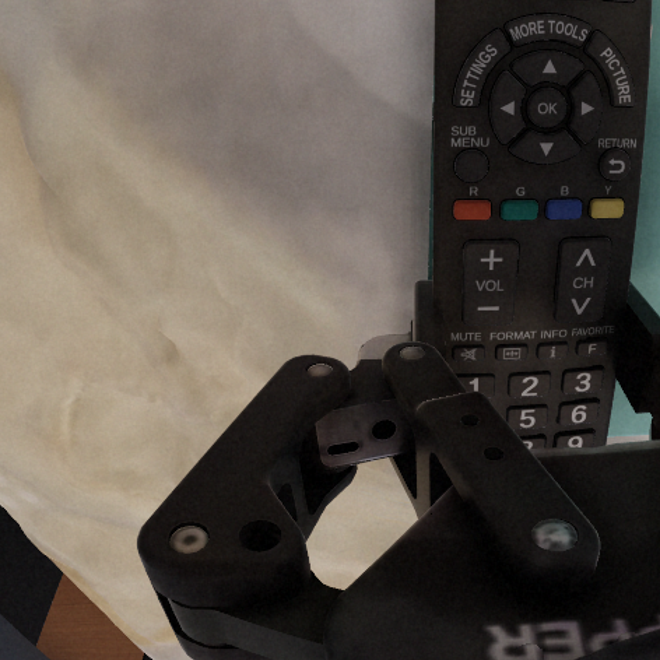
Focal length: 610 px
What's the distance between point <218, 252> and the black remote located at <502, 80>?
0.111 metres.
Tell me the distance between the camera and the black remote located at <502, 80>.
0.116 metres.
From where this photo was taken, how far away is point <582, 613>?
0.066 metres.
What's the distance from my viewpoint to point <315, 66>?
0.170 metres.
